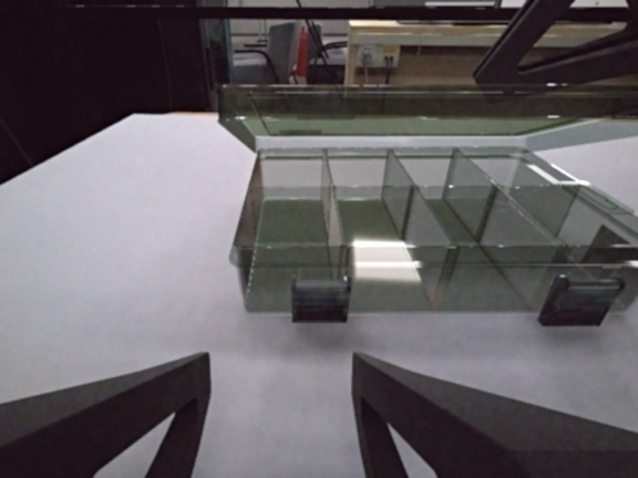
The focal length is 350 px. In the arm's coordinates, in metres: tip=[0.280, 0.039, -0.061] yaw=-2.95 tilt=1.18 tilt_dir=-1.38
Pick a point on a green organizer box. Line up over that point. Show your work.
Green organizer box: pixel (397, 240)
Where the gripper would land: (283, 431)
Error right in the image ~ 0.069 m
Error up in the image ~ 0.118 m
Image right, in the arm's axes = (cos(yaw), sin(yaw)) = (cos(-2.95), sin(-2.95)) = (-0.982, -0.190)
Image up, in the arm's axes = (-sin(yaw), cos(yaw)) = (0.190, -0.982)
Move = error right * image right + error up * image up = 0.069 * (-0.982, -0.190) + 0.118 * (0.190, -0.982) = (-0.045, -0.129) m
New position = tip + move = (0.280, 0.039) + (-0.045, -0.129) = (0.235, -0.090) m
Length of the move = sqrt((-0.045)**2 + (-0.129)**2) = 0.137 m
Already lined up (within 0.02 m)? 0.137 >= 0.02, so no
